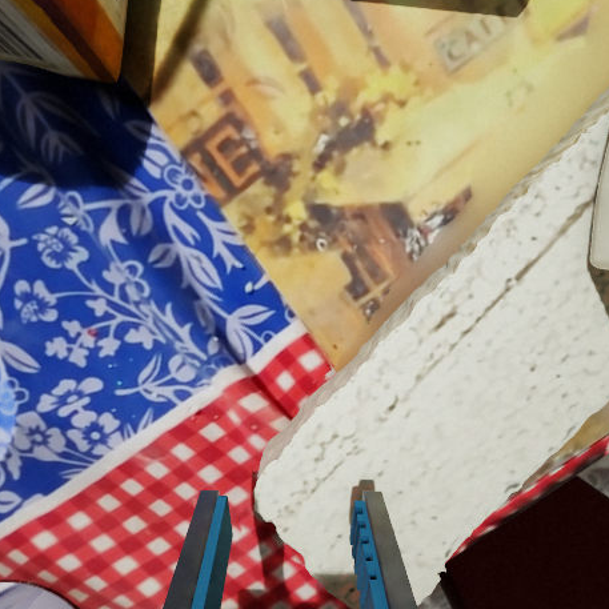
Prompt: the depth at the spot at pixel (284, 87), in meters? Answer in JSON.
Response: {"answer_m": 0.129}

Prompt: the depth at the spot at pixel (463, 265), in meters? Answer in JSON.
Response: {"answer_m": 0.117}

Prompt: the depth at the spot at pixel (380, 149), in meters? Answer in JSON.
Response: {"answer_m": 0.135}

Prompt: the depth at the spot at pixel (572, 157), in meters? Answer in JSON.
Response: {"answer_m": 0.115}

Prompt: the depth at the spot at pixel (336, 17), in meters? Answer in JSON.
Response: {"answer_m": 0.128}

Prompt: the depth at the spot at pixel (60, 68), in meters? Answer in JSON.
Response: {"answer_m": 0.115}

